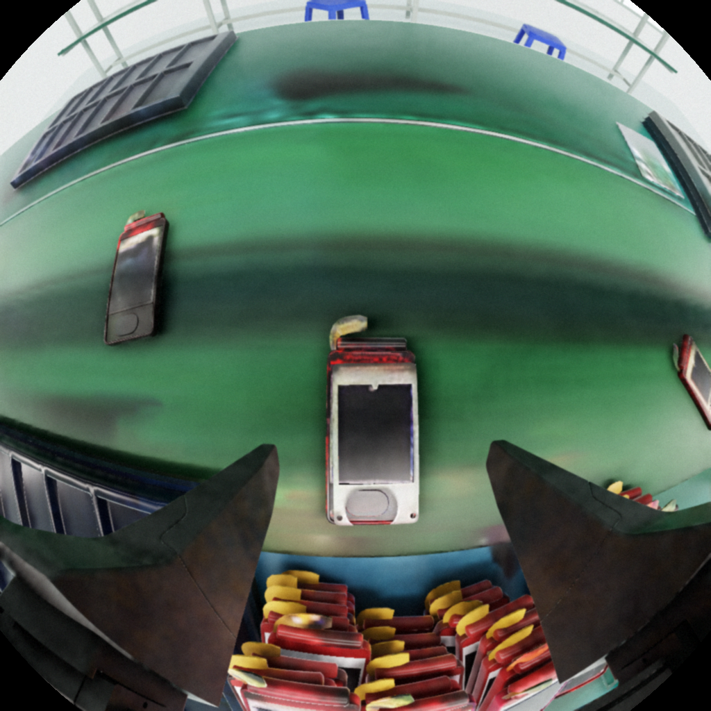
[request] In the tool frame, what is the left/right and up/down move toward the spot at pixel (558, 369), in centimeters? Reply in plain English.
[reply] The in-plane displacement from the gripper axis to the spot at pixel (558, 369) amounts to 13.9 centimeters right and 1.0 centimeters down.
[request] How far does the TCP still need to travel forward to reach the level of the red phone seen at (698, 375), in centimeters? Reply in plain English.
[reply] The approach depth from the fingertips to the red phone seen at (698, 375) is about 8.9 centimeters.
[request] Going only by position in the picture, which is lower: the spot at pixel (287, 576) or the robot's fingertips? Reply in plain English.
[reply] In the picture, the spot at pixel (287, 576) appears lower than the robot's fingertips.
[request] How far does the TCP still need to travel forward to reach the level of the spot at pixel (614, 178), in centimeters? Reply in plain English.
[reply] The approach depth from the fingertips to the spot at pixel (614, 178) is about 21.6 centimeters.
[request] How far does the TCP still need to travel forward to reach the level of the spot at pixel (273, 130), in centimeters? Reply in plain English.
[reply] The approach depth from the fingertips to the spot at pixel (273, 130) is about 22.0 centimeters.
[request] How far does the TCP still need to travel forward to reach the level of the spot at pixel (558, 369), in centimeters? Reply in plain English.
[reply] The approach depth from the fingertips to the spot at pixel (558, 369) is about 10.5 centimeters.
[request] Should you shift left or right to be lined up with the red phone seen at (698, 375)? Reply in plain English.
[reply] Relative to the end effector, the red phone seen at (698, 375) falls on the right.
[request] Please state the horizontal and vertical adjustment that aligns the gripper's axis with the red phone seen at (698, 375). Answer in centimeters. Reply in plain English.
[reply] To center the red phone seen at (698, 375) on the tool axis, the gripper moves 35.2 centimeters right and 1.7 centimeters down.
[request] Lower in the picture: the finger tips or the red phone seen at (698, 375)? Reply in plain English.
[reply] The finger tips are lower in the picture.
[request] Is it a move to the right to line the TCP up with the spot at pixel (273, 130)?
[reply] no
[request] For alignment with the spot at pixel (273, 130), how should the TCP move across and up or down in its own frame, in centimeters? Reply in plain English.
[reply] In gripper coordinates, pointing the fingers straight at the spot at pixel (273, 130) calls for a shift of 9.0 centimeters left and 19.6 centimeters up.
